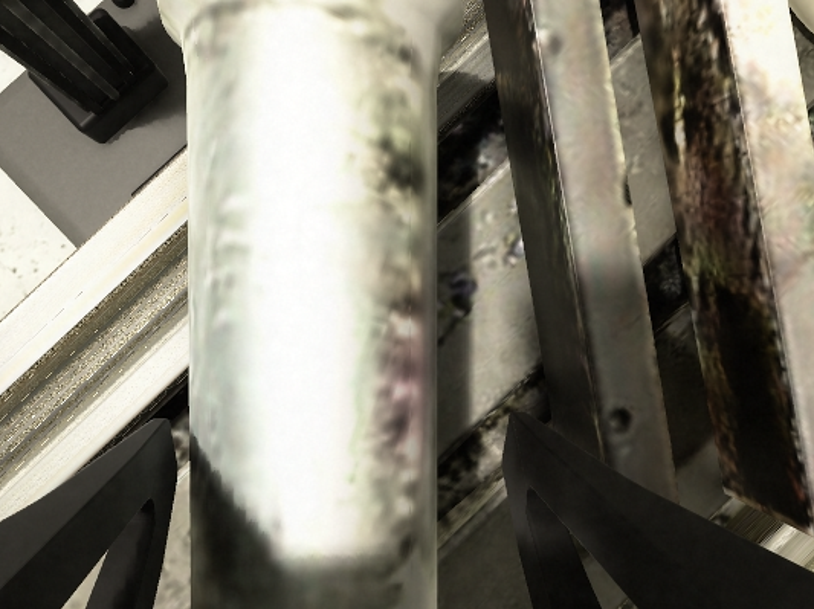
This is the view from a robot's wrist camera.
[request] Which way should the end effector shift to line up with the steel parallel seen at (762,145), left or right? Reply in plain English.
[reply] Pretty sure it's right.
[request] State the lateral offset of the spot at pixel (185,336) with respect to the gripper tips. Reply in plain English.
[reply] Something like 0.039 meters to the left.
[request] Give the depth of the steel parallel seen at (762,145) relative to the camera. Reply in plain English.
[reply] Approximately 0.124 meters.
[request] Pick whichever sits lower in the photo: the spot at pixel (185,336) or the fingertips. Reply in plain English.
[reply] The fingertips are lower in the photo.
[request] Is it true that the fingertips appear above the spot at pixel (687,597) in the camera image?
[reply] Yes.
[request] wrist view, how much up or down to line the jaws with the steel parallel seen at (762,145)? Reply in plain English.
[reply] Looks like 0.048 meters up.
